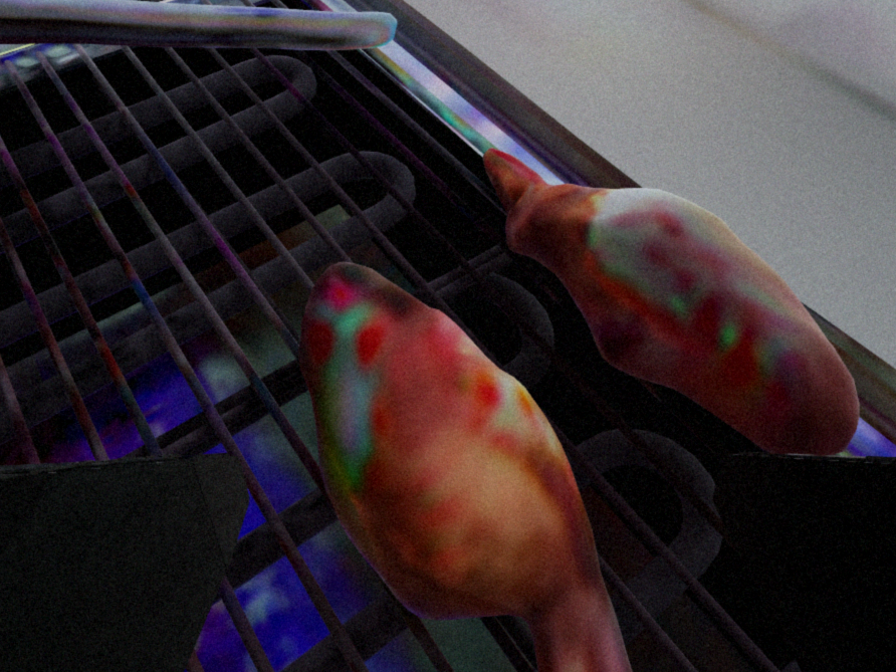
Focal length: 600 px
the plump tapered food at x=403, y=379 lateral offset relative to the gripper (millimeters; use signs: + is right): -17
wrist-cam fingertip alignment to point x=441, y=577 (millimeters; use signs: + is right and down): (-8, 45)
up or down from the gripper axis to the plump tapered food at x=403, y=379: down
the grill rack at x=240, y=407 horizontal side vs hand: left
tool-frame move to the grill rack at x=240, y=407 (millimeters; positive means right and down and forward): (-73, 50, 73)
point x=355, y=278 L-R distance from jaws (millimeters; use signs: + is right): -33
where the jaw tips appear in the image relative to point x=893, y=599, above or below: above
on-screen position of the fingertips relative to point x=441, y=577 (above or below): above
